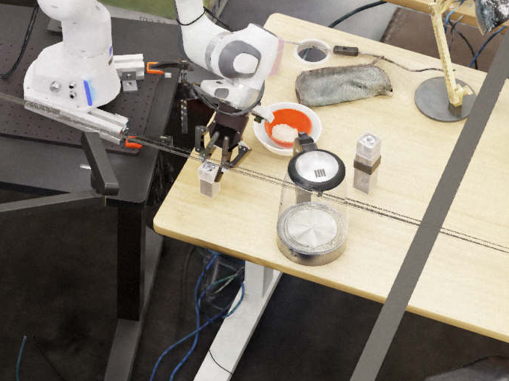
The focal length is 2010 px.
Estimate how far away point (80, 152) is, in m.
4.61
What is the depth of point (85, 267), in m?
5.41
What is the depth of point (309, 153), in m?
4.31
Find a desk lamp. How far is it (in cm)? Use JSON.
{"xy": [451, 90], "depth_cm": 468.0}
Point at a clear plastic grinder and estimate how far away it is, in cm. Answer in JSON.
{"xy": [362, 173], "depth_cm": 452.1}
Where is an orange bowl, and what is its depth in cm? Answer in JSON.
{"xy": [302, 123], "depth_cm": 466.1}
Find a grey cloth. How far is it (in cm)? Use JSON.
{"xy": [312, 87], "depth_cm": 476.1}
